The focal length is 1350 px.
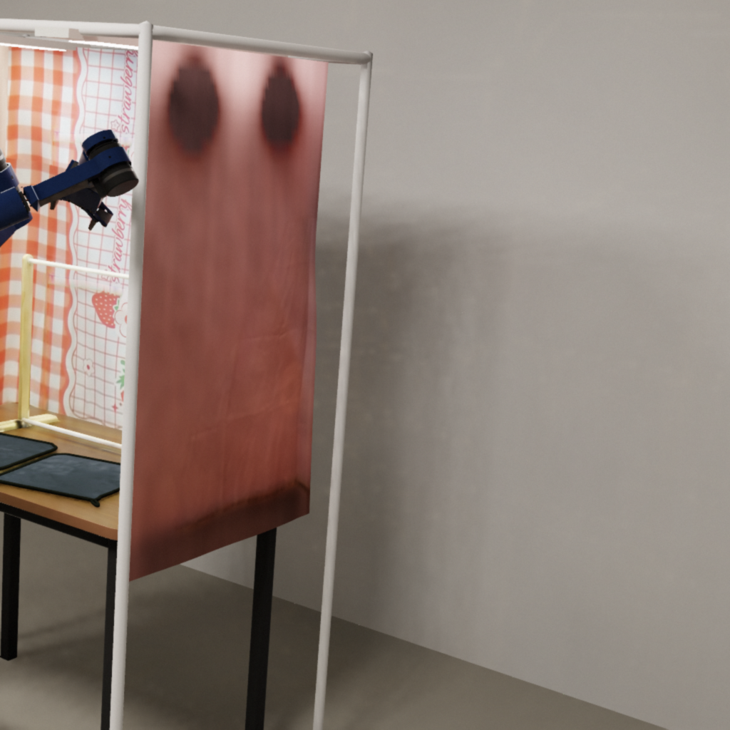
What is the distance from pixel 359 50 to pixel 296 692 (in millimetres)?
1903

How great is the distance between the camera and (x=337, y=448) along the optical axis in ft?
10.558

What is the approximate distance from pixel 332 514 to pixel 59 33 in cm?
130.6

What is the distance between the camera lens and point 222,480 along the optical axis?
299.6cm

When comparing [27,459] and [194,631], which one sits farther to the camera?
[194,631]

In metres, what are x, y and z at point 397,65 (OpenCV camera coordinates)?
(0.096, -0.889, 4.014)

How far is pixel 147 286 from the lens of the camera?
267.8 cm

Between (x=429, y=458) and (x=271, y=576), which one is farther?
(x=429, y=458)

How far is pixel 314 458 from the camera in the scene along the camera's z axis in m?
4.364

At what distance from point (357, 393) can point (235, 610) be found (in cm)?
82.1

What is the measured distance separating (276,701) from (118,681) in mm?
1097

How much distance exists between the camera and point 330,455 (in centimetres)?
432.4

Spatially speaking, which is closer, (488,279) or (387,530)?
(488,279)

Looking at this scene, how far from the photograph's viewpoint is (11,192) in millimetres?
2334

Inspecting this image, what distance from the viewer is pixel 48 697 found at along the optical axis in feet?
11.999

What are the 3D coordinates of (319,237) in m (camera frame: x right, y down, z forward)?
(-0.142, -0.403, 4.250)

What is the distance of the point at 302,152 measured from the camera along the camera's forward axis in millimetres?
3084
